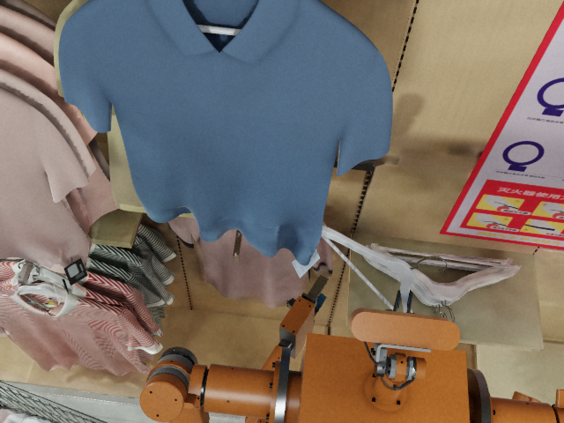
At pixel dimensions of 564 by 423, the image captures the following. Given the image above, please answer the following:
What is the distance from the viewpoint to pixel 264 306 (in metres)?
2.55

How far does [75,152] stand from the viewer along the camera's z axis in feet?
3.78

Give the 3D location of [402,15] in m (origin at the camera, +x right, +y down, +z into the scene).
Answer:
(0.248, -0.403, 1.277)

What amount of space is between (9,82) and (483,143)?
1109mm

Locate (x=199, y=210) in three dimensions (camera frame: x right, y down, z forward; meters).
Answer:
(-0.167, -0.003, 1.256)

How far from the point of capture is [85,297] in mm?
1802

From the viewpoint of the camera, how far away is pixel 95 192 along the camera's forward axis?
57.04 inches

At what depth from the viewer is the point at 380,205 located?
1.86 meters

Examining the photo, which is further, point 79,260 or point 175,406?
point 79,260

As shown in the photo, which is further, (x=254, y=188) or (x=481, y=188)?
(x=481, y=188)

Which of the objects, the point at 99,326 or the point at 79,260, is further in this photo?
the point at 99,326

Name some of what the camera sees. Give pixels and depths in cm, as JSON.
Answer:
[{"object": "red striped shirt", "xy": [114, 336], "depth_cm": 195.5}, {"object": "hanging blue shirt", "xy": [192, 111], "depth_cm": 102.4}, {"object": "white hanger", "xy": [403, 268], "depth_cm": 155.6}, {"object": "red striped shirts", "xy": [14, 315], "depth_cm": 189.0}]

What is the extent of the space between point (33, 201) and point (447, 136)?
986 mm

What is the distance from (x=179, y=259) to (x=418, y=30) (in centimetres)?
129.8

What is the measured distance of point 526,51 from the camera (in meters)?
1.32

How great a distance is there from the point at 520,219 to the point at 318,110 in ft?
3.56

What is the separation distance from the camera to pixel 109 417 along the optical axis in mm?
2489

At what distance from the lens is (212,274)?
2.22 m
